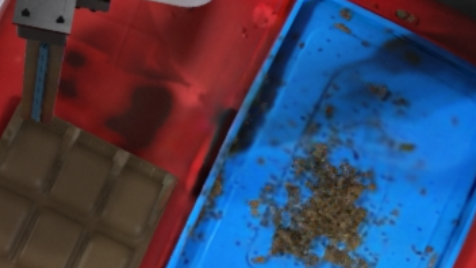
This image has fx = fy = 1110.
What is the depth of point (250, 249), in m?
0.700
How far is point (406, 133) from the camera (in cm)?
72.3
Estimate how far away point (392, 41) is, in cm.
73.3
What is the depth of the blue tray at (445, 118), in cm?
70.6
